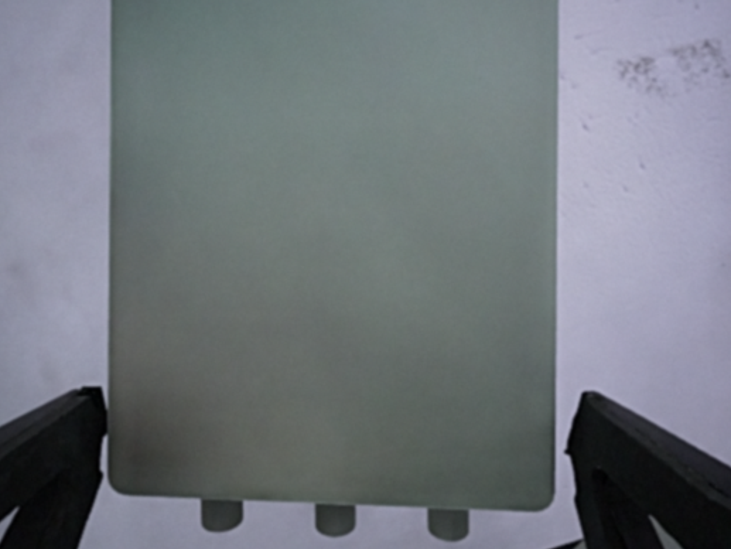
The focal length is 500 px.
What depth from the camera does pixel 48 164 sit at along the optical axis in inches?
9.26

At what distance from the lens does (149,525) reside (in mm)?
247

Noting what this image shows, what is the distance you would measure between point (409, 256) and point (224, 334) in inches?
1.40

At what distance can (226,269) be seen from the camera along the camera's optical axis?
0.288 ft

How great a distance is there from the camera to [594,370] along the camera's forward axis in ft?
0.820

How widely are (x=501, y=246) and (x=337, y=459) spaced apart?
4.8cm

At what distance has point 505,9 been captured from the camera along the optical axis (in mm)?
86

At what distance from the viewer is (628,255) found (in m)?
0.247

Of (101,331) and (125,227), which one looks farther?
(101,331)

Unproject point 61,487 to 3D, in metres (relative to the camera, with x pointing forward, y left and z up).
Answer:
(0.086, 0.052, -0.036)

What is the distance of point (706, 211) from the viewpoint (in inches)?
9.74

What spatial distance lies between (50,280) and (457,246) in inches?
8.88

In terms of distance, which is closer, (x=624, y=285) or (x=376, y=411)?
(x=376, y=411)

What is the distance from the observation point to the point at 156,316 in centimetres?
8.8

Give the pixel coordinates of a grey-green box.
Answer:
[300,273]

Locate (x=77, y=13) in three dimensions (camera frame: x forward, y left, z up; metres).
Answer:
(0.232, 0.137, 0.124)

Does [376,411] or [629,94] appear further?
[629,94]

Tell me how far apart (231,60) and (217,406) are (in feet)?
0.200
